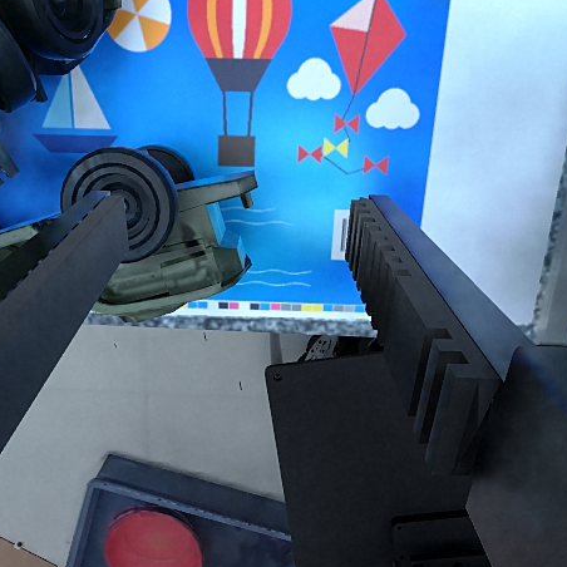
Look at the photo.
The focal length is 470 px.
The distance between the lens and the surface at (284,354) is 1.065 m.
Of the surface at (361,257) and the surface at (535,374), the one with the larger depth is the surface at (361,257).
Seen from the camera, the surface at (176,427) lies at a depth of 1.109 m.
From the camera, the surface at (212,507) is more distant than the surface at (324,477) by 0.308 m.
